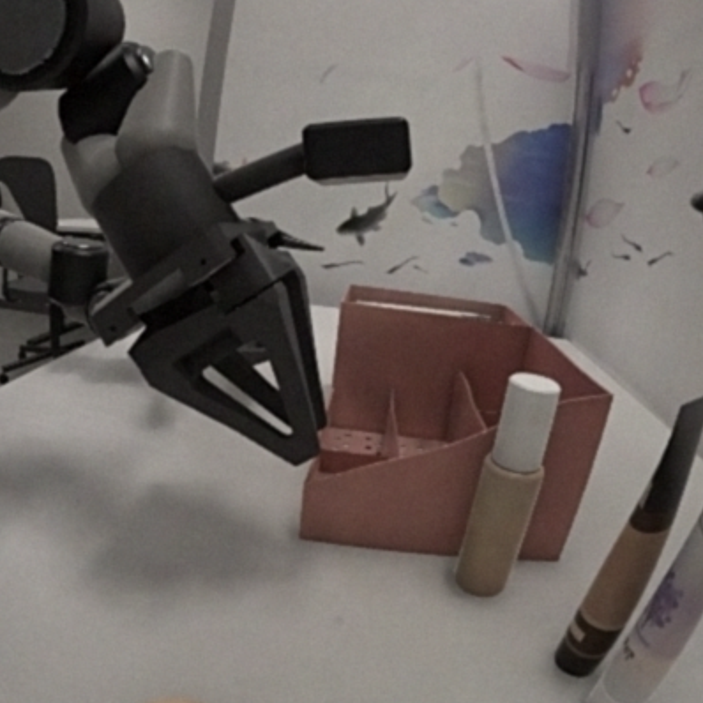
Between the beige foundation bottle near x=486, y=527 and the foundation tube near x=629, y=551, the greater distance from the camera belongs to the beige foundation bottle.
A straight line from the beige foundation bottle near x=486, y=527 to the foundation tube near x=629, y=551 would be 79mm long.
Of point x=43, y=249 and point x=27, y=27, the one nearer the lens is point x=27, y=27.
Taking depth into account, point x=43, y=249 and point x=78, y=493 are 294mm apart.
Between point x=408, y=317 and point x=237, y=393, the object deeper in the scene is point x=237, y=393.
